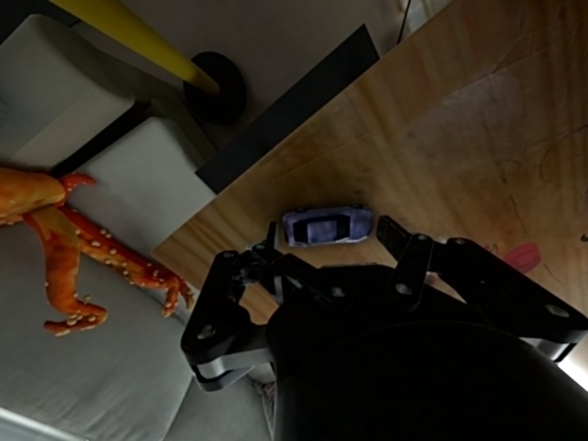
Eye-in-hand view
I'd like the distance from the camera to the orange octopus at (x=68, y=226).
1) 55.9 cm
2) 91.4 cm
1)
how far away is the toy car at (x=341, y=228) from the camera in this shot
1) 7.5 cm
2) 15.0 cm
2)
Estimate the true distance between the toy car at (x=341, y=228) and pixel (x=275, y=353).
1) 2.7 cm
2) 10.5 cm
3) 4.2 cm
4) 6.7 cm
2)
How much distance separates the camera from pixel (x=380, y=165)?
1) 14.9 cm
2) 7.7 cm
1)
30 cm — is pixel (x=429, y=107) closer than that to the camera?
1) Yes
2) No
1)
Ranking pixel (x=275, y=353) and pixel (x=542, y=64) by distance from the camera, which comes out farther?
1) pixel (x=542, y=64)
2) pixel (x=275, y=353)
1)
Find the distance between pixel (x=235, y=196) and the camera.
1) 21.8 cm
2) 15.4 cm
2)
